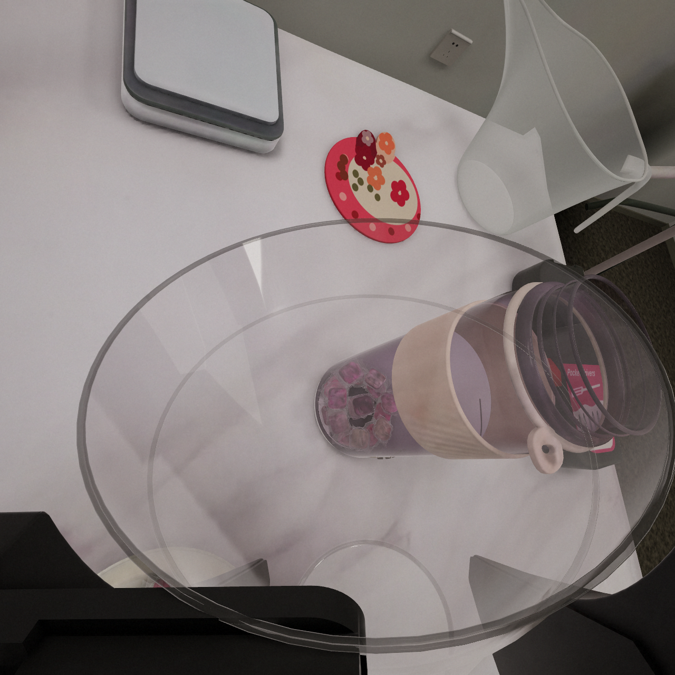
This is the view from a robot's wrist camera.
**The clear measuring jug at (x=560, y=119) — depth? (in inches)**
13.3 inches

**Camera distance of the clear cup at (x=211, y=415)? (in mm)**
99 millimetres

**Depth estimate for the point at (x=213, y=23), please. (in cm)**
32.5 centimetres

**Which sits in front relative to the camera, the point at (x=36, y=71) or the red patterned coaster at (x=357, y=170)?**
the point at (x=36, y=71)

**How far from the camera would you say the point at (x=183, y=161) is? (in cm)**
31.2 centimetres

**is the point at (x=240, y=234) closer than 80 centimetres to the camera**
yes

